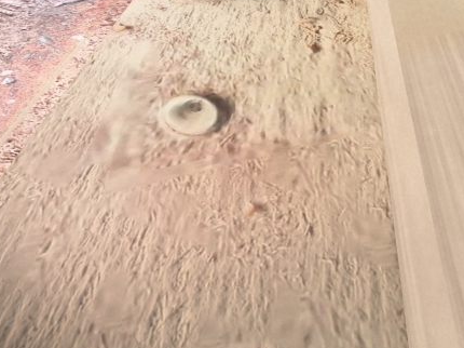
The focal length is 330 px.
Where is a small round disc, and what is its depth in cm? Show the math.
Position in the image: (185, 116)
Endpoints: (164, 112), (228, 112)
Size in the image = 228 - 164 = 64 px
Real size ≈ 10.4 cm
Distance from the camera = focal length × real size / size in the image = 330 × 10.4 / 64 = 53.6 cm
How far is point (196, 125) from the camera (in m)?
0.512
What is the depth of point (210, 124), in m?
0.512
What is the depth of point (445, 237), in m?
0.302
